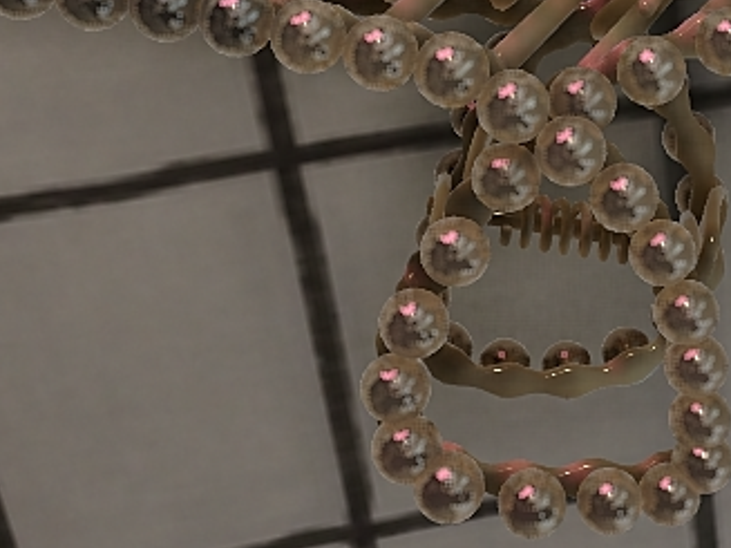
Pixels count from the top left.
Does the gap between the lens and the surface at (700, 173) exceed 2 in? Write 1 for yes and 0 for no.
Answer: 1
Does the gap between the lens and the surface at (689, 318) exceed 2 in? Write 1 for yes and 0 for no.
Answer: 1
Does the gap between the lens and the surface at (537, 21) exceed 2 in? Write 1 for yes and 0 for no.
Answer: 1
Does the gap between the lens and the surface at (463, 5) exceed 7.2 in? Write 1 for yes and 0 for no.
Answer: 0
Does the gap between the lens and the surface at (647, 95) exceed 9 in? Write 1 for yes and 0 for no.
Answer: 0
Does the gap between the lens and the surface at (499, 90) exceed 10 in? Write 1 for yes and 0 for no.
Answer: 0
